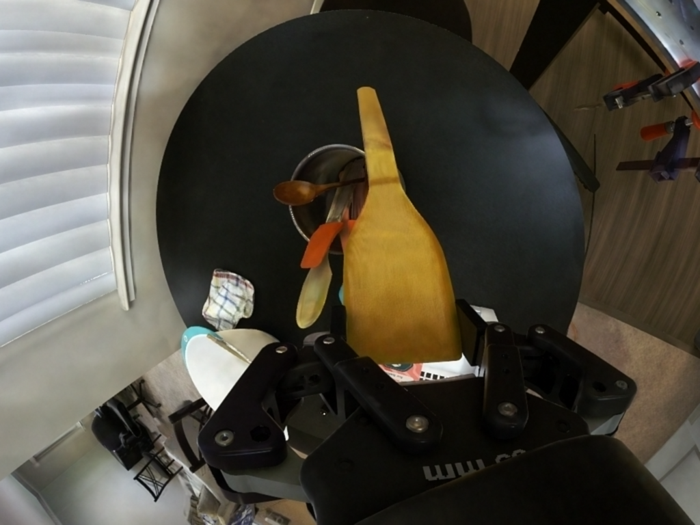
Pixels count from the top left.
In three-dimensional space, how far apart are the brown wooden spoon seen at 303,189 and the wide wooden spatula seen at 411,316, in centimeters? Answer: A straight line from the brown wooden spoon seen at 303,189 to the wide wooden spatula seen at 411,316 would be 29.7 cm long.
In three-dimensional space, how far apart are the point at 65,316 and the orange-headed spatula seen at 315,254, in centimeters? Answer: A straight line from the point at 65,316 to the orange-headed spatula seen at 315,254 would be 77.5 cm long.
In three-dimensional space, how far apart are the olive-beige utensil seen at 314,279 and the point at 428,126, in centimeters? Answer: A straight line from the olive-beige utensil seen at 314,279 to the point at 428,126 would be 31.8 cm long.
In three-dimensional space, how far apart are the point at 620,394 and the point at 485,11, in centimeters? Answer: A straight line from the point at 620,394 to the point at 485,11 would be 143.8 cm long.
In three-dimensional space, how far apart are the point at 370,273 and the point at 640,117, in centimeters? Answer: A straight line from the point at 370,273 to the point at 640,117 would be 150.1 cm long.
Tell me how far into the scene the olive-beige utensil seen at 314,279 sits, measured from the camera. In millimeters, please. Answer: Measured from the camera, the olive-beige utensil seen at 314,279 is 362 mm away.
